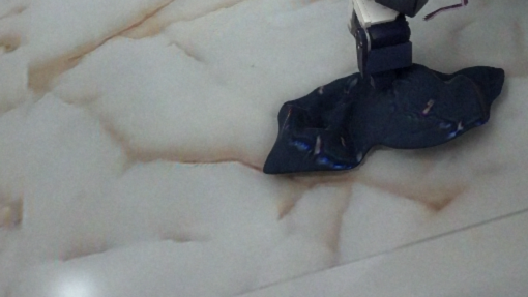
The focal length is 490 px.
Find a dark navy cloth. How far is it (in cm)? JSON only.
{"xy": [421, 116], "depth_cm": 38.0}
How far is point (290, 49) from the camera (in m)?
0.490
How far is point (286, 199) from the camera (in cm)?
40.9
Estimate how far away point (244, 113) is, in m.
0.459
